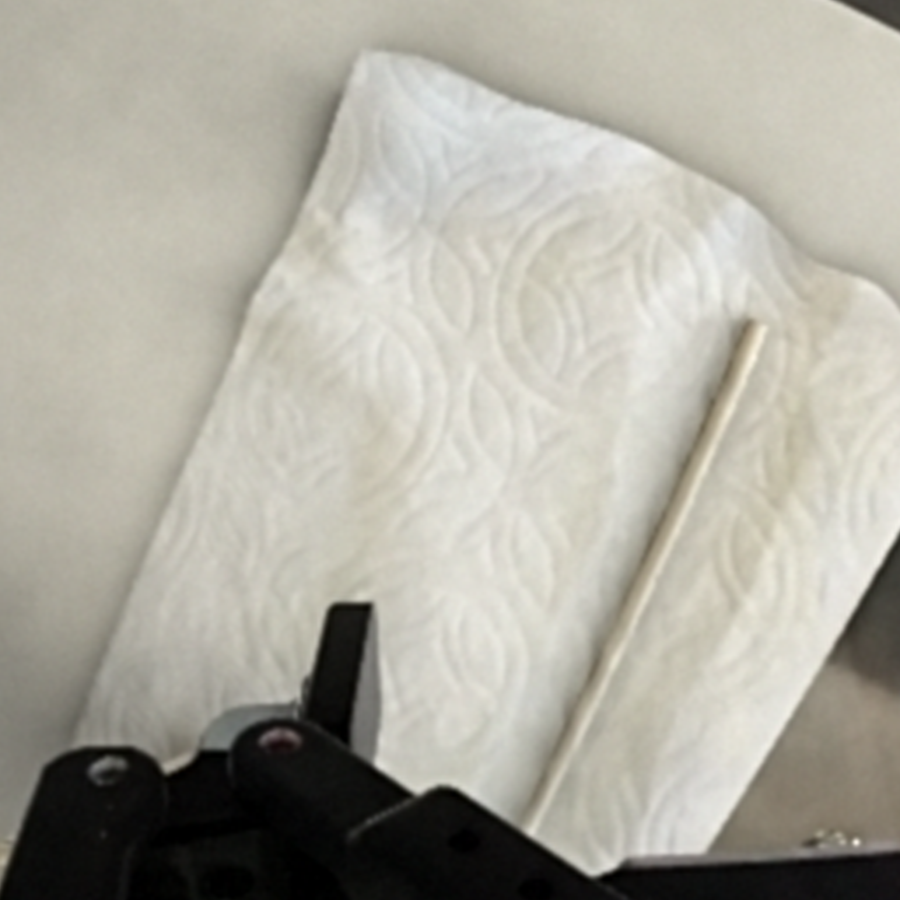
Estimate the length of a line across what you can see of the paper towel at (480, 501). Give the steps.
True span ~ 17.8 cm
Opposite edges: (221, 385), (826, 657)
Apparent span = sqrt((826 - 221)**2 + (657 - 385)**2) = 663 px
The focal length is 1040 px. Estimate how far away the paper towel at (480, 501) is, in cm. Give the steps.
Distance from the camera = focal length * true span / apparent span = 1040 * 17.8 / 663 = 27.9 cm
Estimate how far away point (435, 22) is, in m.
0.26
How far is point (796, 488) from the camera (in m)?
0.25
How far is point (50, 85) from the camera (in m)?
0.28
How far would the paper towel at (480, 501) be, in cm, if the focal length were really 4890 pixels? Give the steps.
Distance from the camera = focal length * true span / apparent span = 4890 * 17.8 / 663 = 131.3 cm
